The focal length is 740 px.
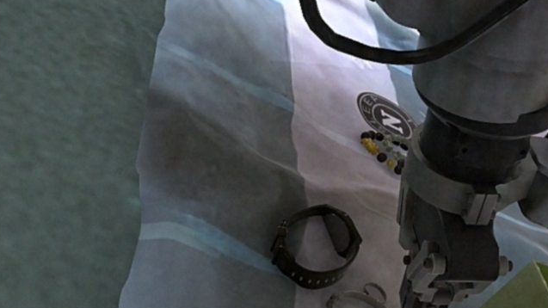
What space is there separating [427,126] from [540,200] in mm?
68

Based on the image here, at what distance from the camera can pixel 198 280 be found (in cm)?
43.7

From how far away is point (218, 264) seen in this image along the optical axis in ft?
1.506

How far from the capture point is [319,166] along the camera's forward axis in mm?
594

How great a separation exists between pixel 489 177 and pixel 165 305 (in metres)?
0.188

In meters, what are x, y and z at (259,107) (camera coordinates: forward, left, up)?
(0.622, 0.012, 0.039)

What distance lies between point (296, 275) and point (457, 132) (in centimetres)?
17.9

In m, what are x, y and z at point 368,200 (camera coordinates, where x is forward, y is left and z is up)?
(0.580, -0.074, -0.037)

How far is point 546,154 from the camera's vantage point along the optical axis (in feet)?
1.200

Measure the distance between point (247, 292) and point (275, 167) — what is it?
0.384ft

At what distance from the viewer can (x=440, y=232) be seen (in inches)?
14.35

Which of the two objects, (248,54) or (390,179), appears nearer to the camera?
(390,179)

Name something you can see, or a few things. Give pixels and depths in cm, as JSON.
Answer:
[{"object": "black band watch", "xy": [351, 237], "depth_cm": 51.3}, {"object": "silver bangle", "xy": [376, 305], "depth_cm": 50.5}]

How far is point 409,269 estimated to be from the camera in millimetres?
394

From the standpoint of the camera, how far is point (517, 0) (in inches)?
9.91

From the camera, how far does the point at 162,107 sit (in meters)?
0.556
